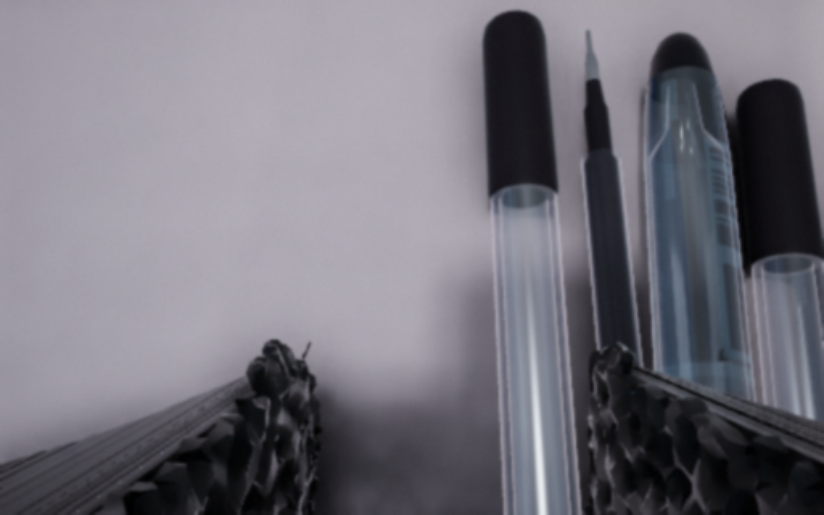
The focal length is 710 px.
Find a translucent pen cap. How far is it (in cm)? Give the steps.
Location: (689, 111)
Edge pixels: (647, 222), (740, 215)
Apparent size = √((740 − 647)² + (222 − 215)²) = 93 px
True size ≈ 1.2 cm
Distance from the camera = focal length × true size ÷ apparent size = 710 × 1.2 ÷ 93 = 9.2 cm
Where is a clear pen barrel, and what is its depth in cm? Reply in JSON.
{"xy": [520, 187], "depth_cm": 9.4}
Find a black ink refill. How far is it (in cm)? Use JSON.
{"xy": [607, 182], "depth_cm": 10.1}
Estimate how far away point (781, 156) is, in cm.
10.2
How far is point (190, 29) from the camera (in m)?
0.106
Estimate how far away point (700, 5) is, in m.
0.124
